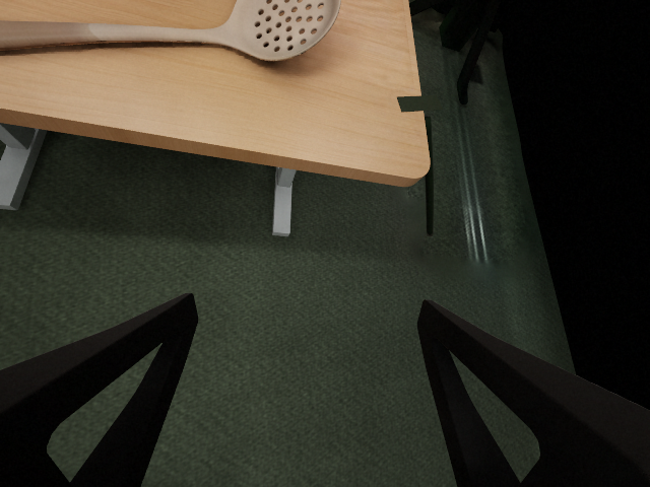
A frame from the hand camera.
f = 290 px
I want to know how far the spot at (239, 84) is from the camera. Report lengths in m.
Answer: 0.259
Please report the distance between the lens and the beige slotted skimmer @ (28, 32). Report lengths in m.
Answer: 0.206
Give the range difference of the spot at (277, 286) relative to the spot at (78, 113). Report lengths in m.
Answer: 0.602
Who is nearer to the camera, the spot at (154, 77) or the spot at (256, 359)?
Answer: spot at (154, 77)
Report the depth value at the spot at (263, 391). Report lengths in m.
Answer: 0.724
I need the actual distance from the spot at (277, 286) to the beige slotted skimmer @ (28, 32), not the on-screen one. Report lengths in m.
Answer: 0.669
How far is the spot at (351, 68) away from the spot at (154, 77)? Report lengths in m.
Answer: 0.189
